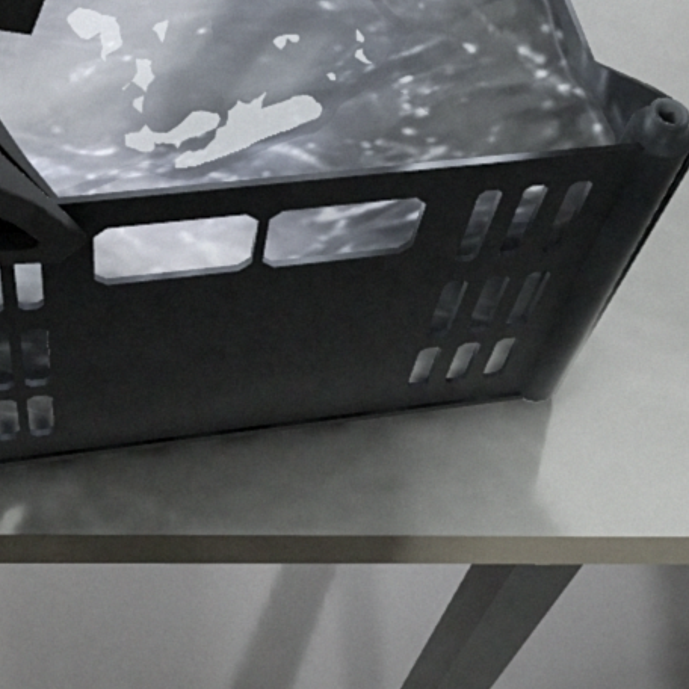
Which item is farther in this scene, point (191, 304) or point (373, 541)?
point (373, 541)

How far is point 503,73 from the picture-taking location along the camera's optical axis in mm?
533

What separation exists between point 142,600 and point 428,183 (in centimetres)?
109.9

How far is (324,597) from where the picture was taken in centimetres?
149.9

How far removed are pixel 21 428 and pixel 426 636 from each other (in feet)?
3.364

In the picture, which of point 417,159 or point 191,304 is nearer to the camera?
point 191,304

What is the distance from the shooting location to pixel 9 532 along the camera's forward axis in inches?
21.24

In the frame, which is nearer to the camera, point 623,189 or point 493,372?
point 623,189

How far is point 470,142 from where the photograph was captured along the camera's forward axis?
1.700 feet

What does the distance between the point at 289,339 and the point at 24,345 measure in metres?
0.096

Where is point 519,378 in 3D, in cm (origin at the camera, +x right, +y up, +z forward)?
(7.3, -1.4, 58.6)

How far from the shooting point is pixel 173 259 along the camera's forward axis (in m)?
0.494

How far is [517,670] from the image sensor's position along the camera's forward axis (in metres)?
1.490

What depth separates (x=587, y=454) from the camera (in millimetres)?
593

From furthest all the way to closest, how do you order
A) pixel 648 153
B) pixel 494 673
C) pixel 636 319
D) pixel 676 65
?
1. pixel 494 673
2. pixel 676 65
3. pixel 636 319
4. pixel 648 153

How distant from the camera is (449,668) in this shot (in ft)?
3.224

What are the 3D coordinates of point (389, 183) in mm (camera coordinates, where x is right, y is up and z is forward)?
(14, 51, 440)

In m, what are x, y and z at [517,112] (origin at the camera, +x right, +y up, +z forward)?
(0.064, 0.086, 0.517)

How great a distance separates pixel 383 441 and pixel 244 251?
12.4 cm

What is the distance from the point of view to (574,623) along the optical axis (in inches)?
60.07

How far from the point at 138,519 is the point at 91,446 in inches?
1.36

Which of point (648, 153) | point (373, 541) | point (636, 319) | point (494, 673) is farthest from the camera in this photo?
point (494, 673)

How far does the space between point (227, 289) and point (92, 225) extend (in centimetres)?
6.4
